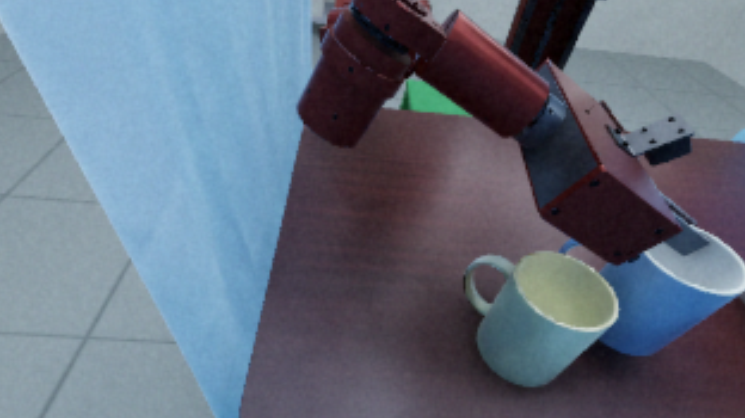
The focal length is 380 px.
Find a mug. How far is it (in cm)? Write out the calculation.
Location: (516, 337)
Edges: (480, 351), (578, 260)
Size in the image = √((578 - 480)² + (351 - 260)²) = 134 px
Real size ≈ 11.8 cm
Distance from the camera = focal length · real size / size in the image = 380 · 11.8 / 134 = 33.5 cm
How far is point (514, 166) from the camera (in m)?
0.598
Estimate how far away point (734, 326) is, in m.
0.417
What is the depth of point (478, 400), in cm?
33.3
